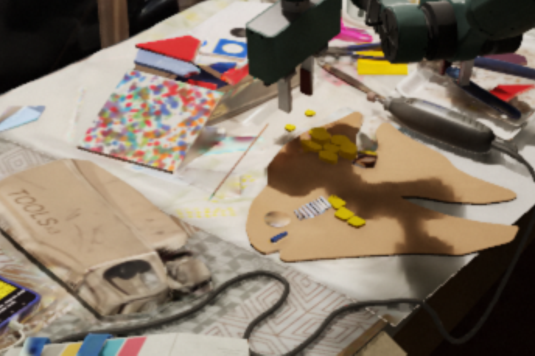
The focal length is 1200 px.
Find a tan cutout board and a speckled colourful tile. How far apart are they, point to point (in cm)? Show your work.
Tan cutout board: pixel (406, 174), depth ≈ 153.8 cm
Speckled colourful tile: pixel (164, 137), depth ≈ 156.0 cm
Offset across the image ≈ 31.8 cm
Depth offset = 156.0 - 153.8 = 2.2 cm
Total distance = √(offset across the image² + depth offset²) = √(31.8² + 2.2²) = 31.9 cm
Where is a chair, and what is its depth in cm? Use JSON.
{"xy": [111, 11], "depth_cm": 198.8}
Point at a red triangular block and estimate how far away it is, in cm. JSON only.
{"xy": [173, 50], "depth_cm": 166.7}
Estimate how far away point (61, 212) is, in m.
1.41
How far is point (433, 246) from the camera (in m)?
1.41
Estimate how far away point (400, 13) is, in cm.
118.6
